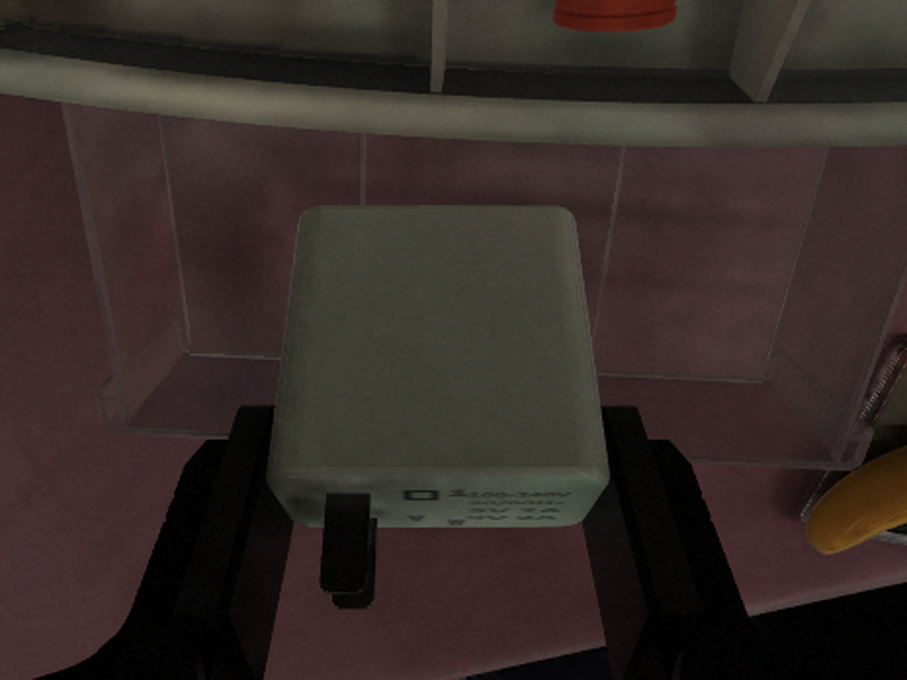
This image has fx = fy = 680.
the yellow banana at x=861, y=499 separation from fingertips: 342 millimeters
